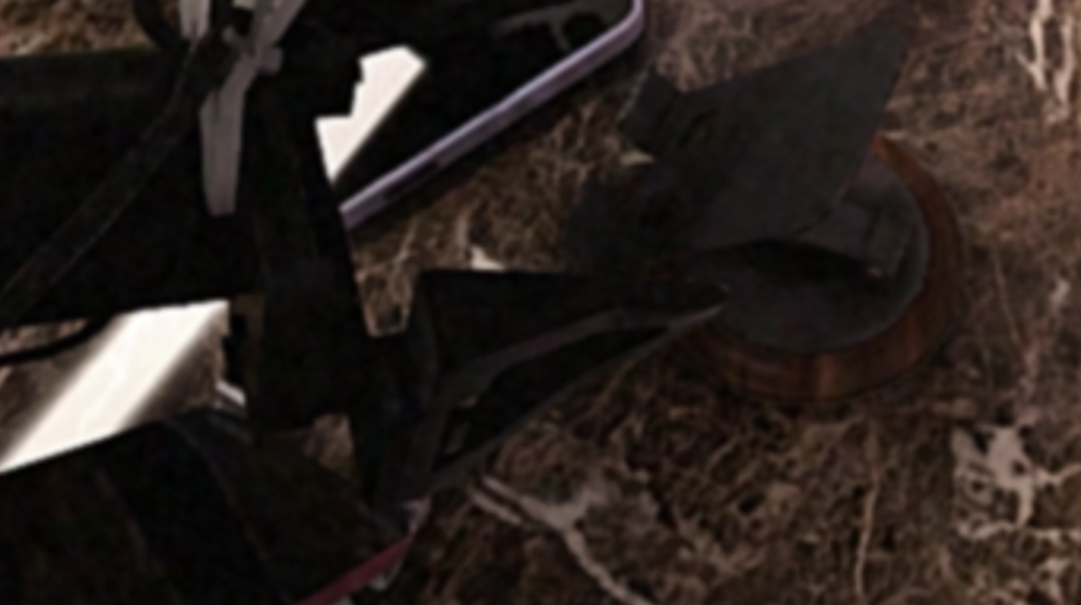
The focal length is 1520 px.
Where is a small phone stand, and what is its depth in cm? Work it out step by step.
Pixel: (835, 254)
Edge pixels: (570, 256), (953, 203)
Span in the image = sqrt((953 - 570)^2 + (256 - 203)^2) = 387 px
Actual span: about 11.3 cm
Distance from the camera = focal length * actual span / span in the image = 1520 * 11.3 / 387 = 44.4 cm
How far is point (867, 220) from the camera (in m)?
0.425
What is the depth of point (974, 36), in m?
0.486
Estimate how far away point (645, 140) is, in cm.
45.7
